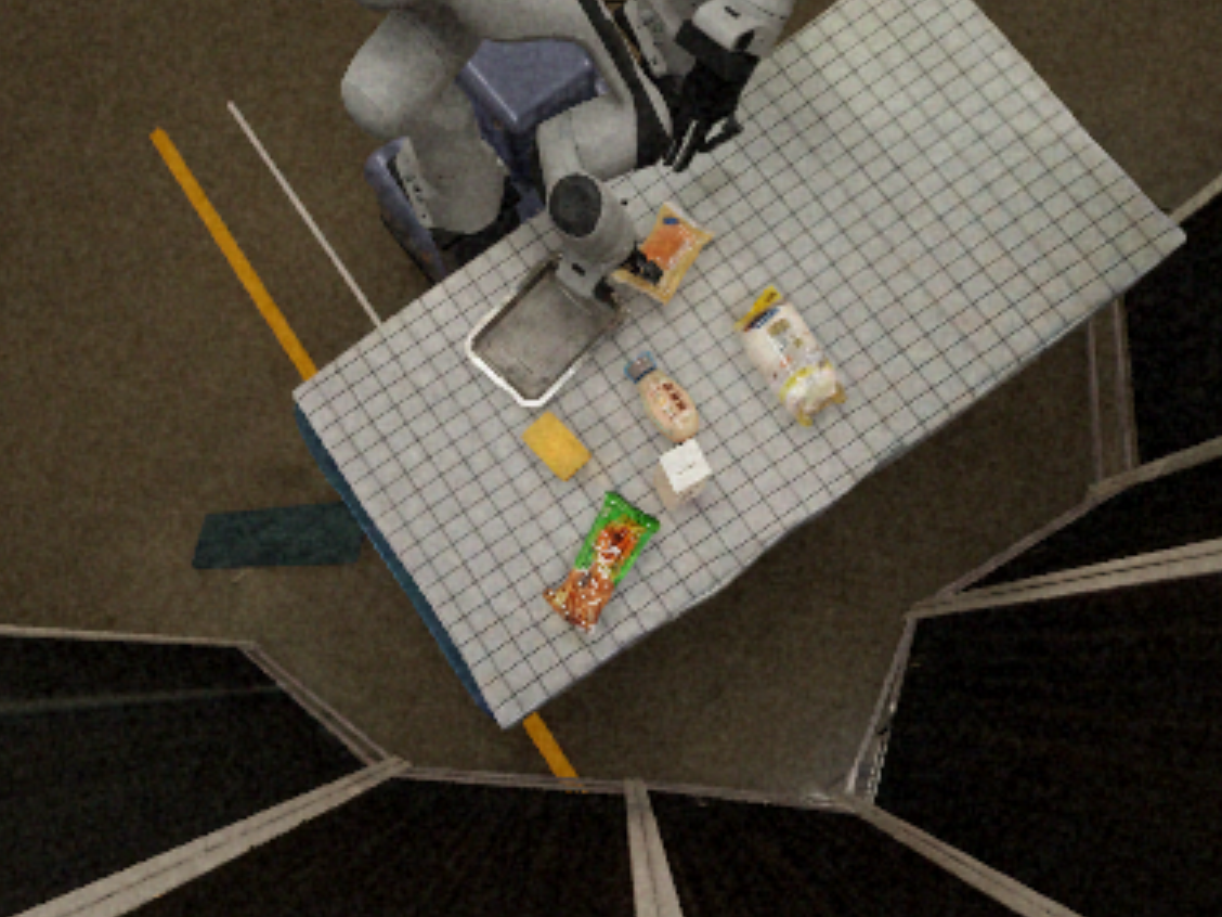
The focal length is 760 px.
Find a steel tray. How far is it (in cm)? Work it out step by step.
Location: (518, 359)
Endpoints: (508, 292), (581, 365)
Size in the image = √((581 - 508)² + (365 - 292)²) = 103 px
True size ≈ 18.4 cm
Distance = focal length · true size / size in the image = 760 · 18.4 / 103 = 135.8 cm
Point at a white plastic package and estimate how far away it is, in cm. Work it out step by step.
Location: (807, 388)
Endpoints: (754, 306), (823, 409)
Size in the image = √((823 - 754)² + (409 - 306)²) = 124 px
True size ≈ 21.1 cm
Distance = focal length · true size / size in the image = 760 · 21.1 / 124 = 129.3 cm
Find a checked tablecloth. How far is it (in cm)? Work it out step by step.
Location: (898, 248)
Endpoints: (403, 563), (1055, 95)
Size in the image = √((1055 - 403)² + (563 - 95)²) = 803 px
True size ≈ 137.6 cm
Distance = focal length · true size / size in the image = 760 · 137.6 / 803 = 130.2 cm
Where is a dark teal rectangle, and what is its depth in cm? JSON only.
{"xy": [255, 538], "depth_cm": 210.7}
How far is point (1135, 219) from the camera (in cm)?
126.6
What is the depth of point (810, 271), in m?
1.310
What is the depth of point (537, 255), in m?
1.362
